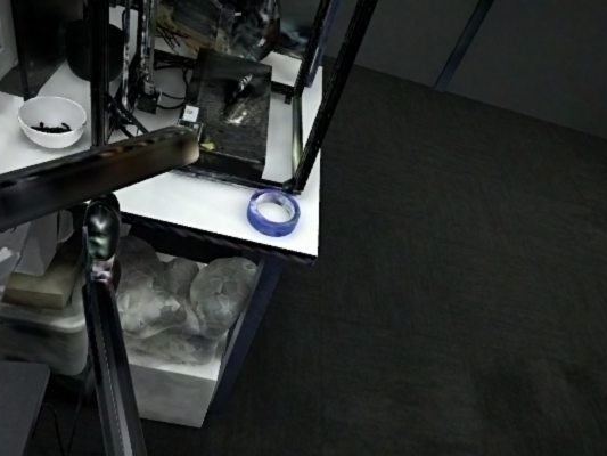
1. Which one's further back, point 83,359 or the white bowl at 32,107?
Point 83,359.
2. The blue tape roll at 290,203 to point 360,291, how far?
~120 cm.
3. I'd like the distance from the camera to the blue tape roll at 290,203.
~95 cm.
